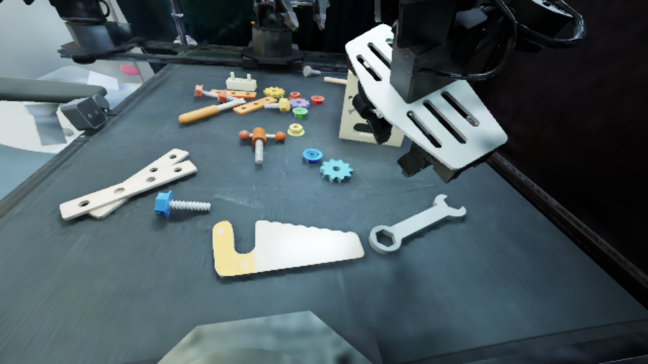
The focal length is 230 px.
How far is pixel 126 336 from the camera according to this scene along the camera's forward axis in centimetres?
20.0

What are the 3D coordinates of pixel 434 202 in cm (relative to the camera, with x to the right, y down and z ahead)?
(16.6, 3.1, 35.1)

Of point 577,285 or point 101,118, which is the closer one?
point 577,285

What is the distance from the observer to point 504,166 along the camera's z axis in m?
0.425

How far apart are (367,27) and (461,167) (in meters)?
0.966

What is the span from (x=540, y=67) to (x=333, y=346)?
1.681 feet

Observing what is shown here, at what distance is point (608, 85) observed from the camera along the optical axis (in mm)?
306

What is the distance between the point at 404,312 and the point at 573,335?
0.171m

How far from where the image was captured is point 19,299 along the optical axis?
21.3cm

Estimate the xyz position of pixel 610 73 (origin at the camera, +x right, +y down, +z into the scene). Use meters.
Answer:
(0.371, -0.141, 0.304)

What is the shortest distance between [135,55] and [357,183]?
31.69 inches

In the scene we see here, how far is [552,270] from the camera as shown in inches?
11.37

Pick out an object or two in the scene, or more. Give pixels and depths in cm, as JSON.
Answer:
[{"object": "cream strip", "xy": [69, 210], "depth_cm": 27.6}, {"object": "orange strip", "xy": [264, 100], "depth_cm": 57.4}, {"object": "grey toy wrench", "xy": [433, 212], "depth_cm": 33.1}, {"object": "blue gear", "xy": [326, 169], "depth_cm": 38.4}]

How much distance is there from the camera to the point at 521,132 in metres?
0.418

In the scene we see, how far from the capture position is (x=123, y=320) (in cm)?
20.8

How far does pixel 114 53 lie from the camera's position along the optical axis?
0.697 meters

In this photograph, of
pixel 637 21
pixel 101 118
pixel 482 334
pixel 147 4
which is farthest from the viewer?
pixel 147 4

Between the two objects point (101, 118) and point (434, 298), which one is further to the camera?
point (101, 118)
